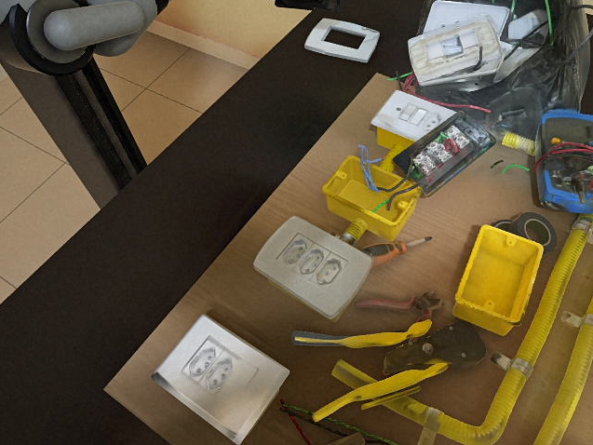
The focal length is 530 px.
The empty yellow outlet box near (504, 255) is at a depth of 24.6 inches.
Measured in 3D, the distance from the white double outlet plate near (222, 379) to pixel (243, 365) is 1.1 inches.
The camera sees pixel (551, 114) at a depth of 27.0 inches.
By my estimate, pixel (500, 309) is 23.4 inches from the camera.
